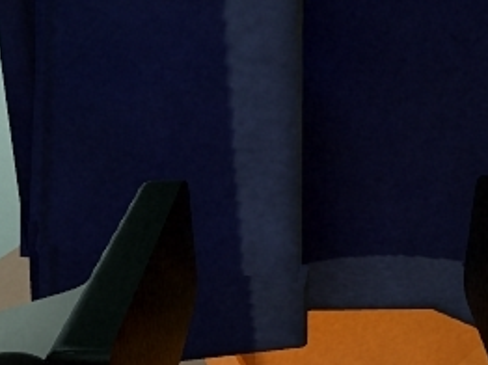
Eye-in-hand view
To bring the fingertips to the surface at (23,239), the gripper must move seven centimetres left, three centimetres down and four centimetres forward.
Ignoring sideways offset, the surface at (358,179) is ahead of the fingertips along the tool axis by nine centimetres.
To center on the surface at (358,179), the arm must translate right.
